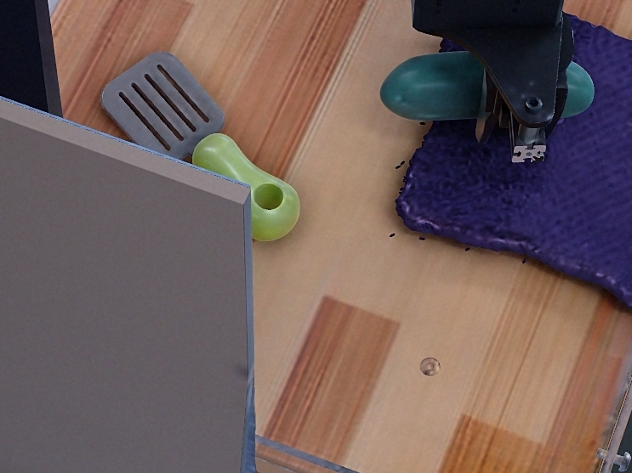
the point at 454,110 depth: 0.696 m
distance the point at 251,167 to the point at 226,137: 0.016 m
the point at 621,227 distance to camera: 0.705 m
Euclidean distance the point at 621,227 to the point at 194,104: 0.162 m
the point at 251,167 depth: 0.711 m
